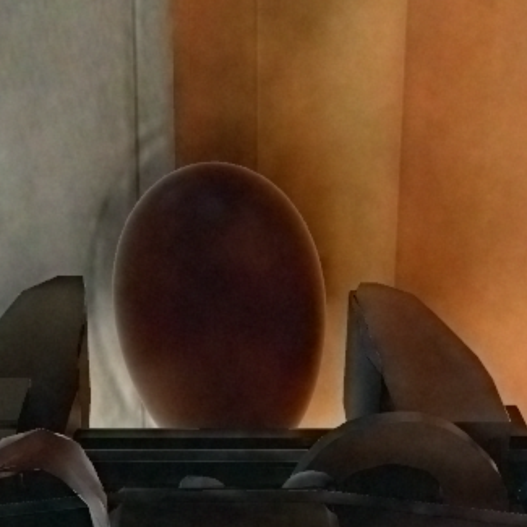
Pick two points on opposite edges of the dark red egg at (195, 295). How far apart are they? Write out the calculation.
True size ≈ 3.8 cm
Edge pixels: (111, 295), (325, 295)
Size in pixels = 325 − 111 = 214 px
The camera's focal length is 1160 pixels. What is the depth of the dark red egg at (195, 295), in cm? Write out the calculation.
Depth = focal length × true size ÷ size in pixels = 1160 × 3.8 ÷ 214 = 20.6 cm
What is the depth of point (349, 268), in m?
0.221
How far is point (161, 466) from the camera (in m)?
0.161
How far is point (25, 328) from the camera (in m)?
0.183
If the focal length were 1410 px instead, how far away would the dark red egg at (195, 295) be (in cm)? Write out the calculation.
Depth = focal length × true size ÷ size in pixels = 1410 × 3.8 ÷ 214 = 25.0 cm
